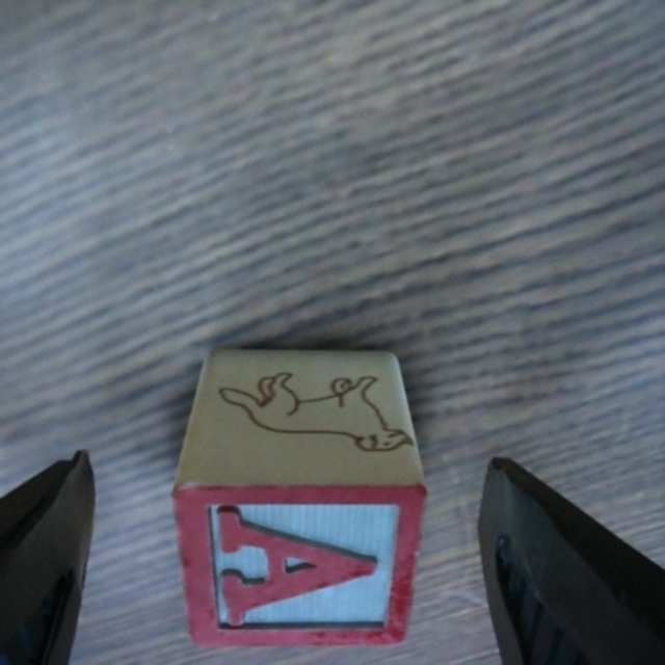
Question: Are the gripper and the spot at <293, 356> aligned to within 30 millimeters? (Y/N)
Answer: Y

Question: What's the distance from the claw tips to the spot at <183, 15>? Use millimetres. Just the number.
Answer: 65

Question: How far left or right, up or down, and forward or back must the fingertips move to reach the spot at <337, 253>? Use millimetres. Just the number. Count right and up and forward as positive.
Answer: (+8, +33, +13)

